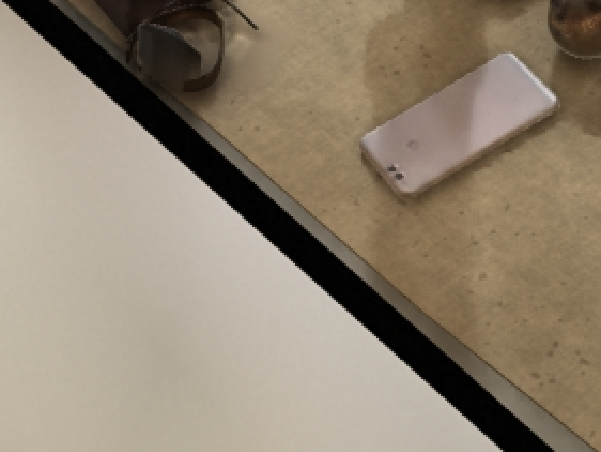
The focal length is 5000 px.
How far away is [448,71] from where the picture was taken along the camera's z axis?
402.4cm

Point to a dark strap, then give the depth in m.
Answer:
[159,61], 3.980 m

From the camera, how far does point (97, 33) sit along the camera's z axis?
4.04m

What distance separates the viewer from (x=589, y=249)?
12.806ft

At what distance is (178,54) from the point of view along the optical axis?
13.002 feet

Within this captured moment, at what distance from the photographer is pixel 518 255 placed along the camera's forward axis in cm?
389.5

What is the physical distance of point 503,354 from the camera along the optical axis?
3827mm

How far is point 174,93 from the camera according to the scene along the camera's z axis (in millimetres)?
3993

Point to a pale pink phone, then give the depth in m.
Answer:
(415, 157), 3.946 m

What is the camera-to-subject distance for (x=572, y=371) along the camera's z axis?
12.527ft
